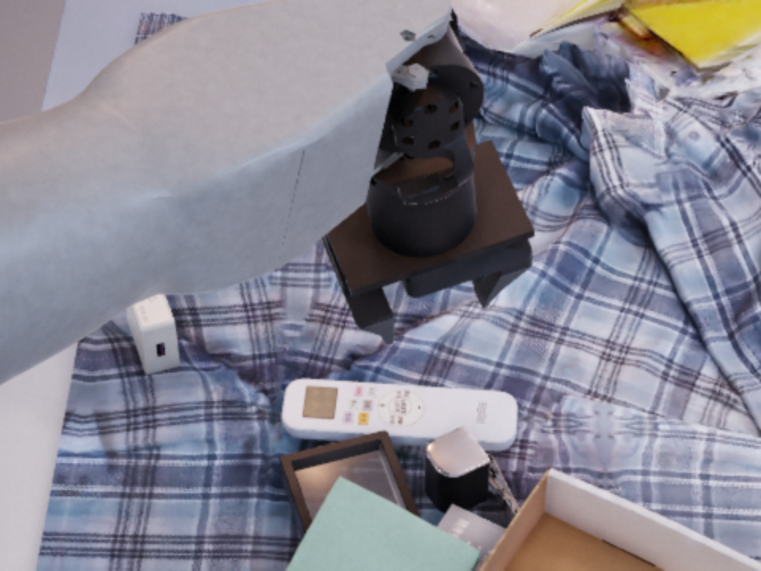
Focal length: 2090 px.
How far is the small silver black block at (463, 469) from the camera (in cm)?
128.6
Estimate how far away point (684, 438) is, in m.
1.35
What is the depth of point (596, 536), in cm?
129.2
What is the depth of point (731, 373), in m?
1.38
